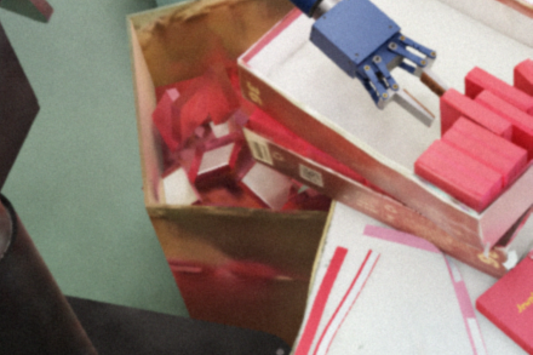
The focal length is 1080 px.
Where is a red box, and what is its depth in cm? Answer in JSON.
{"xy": [487, 119], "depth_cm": 127.3}
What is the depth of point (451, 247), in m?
1.363
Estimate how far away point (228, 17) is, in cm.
209.4
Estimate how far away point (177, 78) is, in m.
2.215
